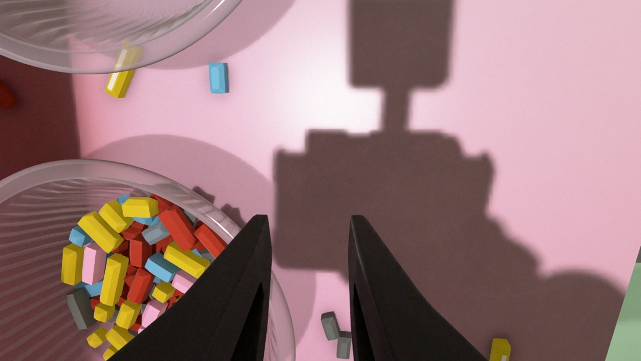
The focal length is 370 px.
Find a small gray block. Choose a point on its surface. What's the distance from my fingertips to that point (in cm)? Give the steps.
Where the fingertips would meet: at (309, 232), depth ≈ 8.9 cm
Small gray block: at (342, 348), depth ≈ 21.4 cm
Ahead = object depth - fingertip depth = 21.4 - 8.9 = 12.5 cm
Right of the fingertips ≈ 1.5 cm
Down from the fingertips ≈ 8.5 cm
Distance = √(ahead² + right² + down²) = √(12.5² + 1.5² + 8.5²) = 15.2 cm
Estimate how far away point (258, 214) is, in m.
0.083
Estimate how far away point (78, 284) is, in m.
0.216
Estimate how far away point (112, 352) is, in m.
0.212
